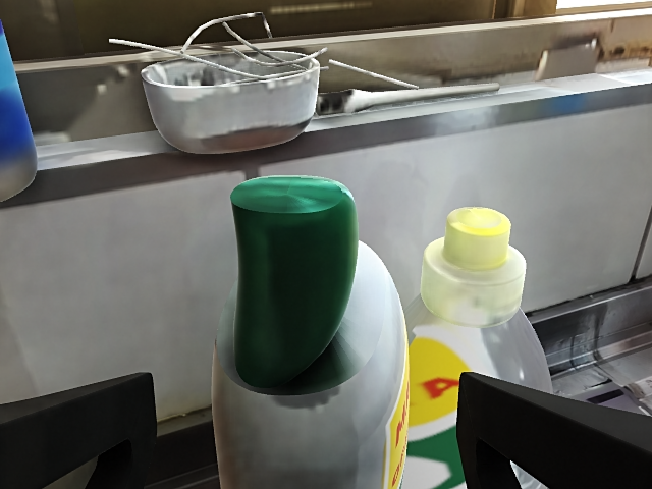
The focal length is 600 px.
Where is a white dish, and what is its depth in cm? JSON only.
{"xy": [236, 106], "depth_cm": 29.3}
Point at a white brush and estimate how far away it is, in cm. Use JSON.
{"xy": [357, 103], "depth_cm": 36.7}
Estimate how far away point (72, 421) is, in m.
0.08
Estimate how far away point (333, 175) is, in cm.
36.1
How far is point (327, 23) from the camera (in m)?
0.39
